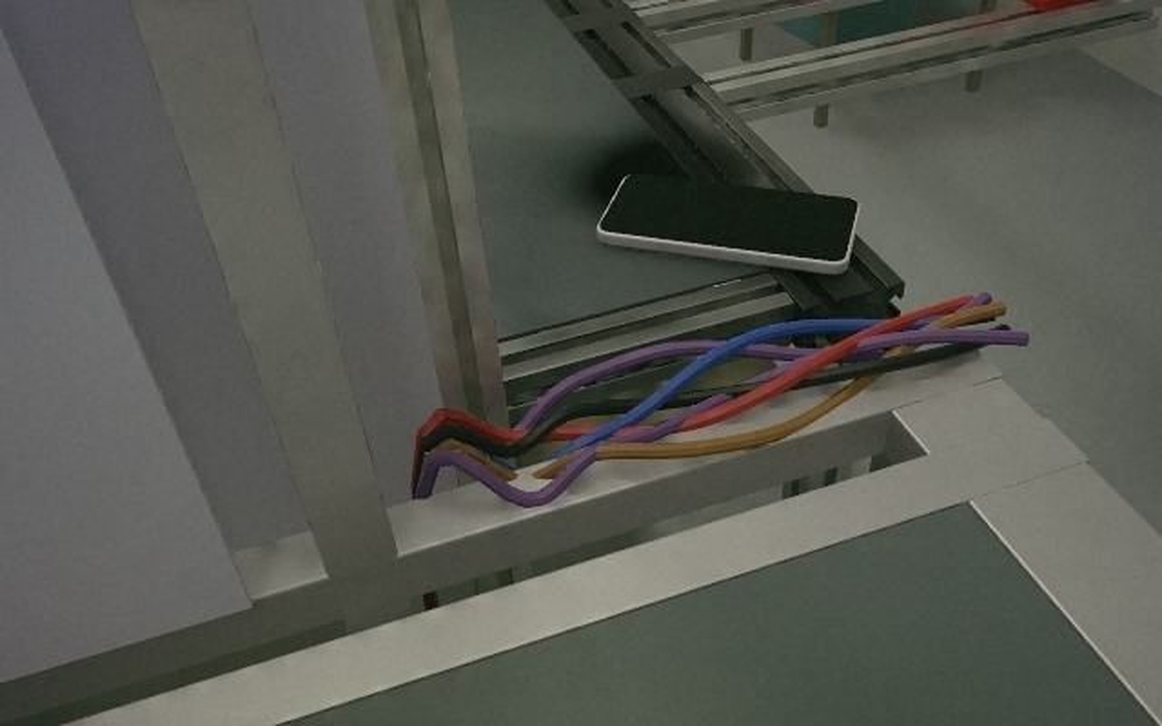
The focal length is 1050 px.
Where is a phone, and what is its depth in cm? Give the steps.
Pixel: (714, 220)
Opposite edges: (608, 205), (854, 238)
Apparent size = √((854 - 608)² + (238 - 205)²) = 248 px
Real size ≈ 14.0 cm
Distance = focal length × real size / apparent size = 1050 × 14.0 / 248 = 59.3 cm
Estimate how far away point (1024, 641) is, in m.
0.386
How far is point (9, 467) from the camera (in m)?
0.342
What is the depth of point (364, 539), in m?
0.423
